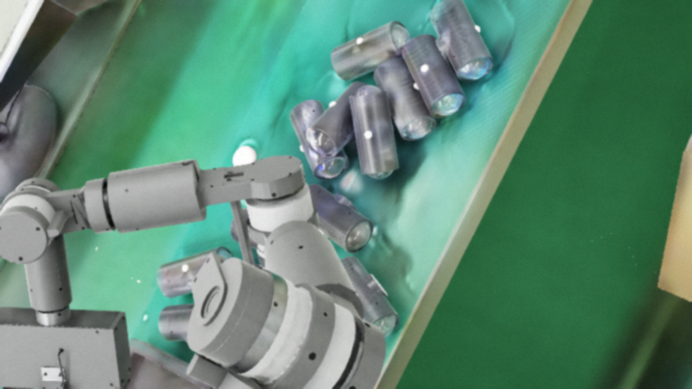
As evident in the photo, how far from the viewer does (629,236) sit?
83.11 inches

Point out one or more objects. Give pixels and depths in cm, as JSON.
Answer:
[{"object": "cylinder", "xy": [393, 38], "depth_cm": 153.9}]

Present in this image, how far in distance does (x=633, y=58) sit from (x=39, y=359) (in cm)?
130.8

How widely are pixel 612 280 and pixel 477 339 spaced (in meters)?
0.276

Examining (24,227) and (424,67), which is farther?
(424,67)

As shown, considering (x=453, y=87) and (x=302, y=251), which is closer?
(x=302, y=251)

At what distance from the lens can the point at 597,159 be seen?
218.9 cm

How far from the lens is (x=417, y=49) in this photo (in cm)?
151.8

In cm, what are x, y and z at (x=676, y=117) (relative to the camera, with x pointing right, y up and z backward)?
(59.3, 13.8, -213.4)

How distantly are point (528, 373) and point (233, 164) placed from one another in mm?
758

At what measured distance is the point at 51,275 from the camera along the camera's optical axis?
51.97 inches

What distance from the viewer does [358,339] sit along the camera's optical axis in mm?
1010

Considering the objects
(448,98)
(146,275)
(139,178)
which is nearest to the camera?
(139,178)

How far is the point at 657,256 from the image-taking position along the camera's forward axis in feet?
6.801

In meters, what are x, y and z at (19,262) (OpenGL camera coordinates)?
(-0.340, -0.071, -1.236)

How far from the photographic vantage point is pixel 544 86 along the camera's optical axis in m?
1.500

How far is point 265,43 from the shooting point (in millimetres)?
1731

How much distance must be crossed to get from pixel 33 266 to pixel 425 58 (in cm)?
54.9
